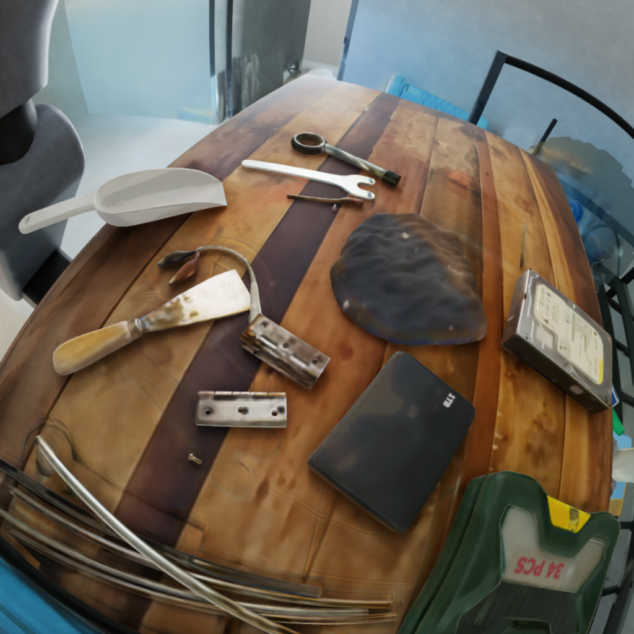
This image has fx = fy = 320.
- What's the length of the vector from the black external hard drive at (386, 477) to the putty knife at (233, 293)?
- 18.5 cm.
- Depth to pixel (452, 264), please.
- 28.2 cm.
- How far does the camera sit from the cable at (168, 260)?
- 26.5 cm.
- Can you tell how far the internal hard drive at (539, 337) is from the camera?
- 25.2 cm.
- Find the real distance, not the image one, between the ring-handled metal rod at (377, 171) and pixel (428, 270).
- 17.9 cm.
